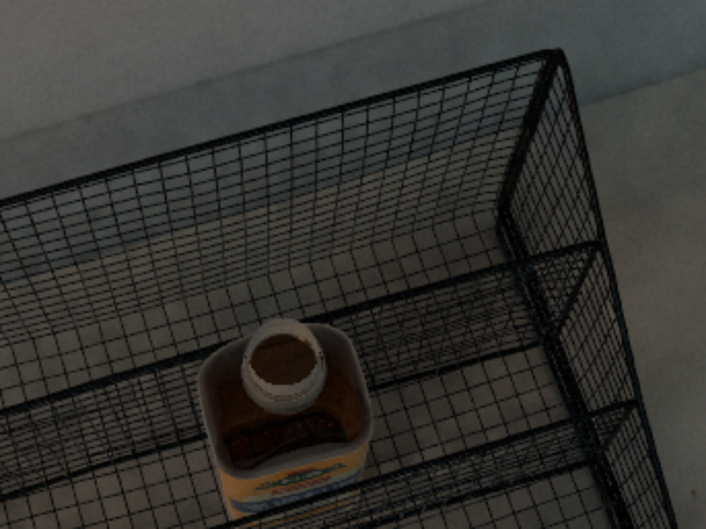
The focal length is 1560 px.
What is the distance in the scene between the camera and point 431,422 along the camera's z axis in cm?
89.0

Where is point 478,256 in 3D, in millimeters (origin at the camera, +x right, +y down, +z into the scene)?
(78, -5, 969)

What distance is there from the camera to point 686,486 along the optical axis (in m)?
0.926

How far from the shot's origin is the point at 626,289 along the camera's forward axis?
0.965 meters

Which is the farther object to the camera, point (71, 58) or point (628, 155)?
point (628, 155)

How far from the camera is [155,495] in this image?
0.914 metres

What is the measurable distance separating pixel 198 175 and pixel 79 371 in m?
0.142

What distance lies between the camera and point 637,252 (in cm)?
97.3

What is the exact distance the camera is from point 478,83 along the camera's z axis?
2.997 feet

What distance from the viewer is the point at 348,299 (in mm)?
957

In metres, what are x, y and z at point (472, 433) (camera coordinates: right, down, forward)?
(0.068, 0.096, 0.888)

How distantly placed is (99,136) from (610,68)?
0.333m

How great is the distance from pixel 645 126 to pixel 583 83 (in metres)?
0.059

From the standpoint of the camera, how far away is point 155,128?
822 mm

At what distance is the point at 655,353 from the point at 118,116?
366 mm

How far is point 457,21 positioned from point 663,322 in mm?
250

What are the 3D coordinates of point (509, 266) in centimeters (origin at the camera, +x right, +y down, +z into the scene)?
(7.6, 0.1, 75.9)

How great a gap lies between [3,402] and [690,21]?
461 millimetres

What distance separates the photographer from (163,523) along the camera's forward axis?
35.76 inches
